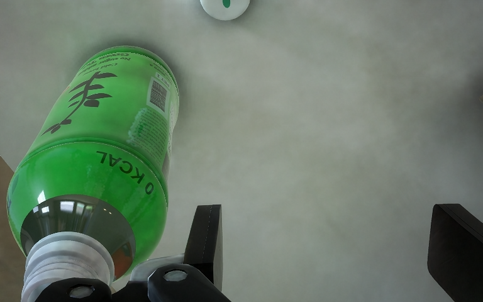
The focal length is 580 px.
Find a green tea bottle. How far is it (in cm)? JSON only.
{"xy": [55, 213], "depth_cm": 21.5}
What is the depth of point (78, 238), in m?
0.205
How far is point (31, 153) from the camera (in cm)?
24.0
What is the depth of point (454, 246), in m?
0.151
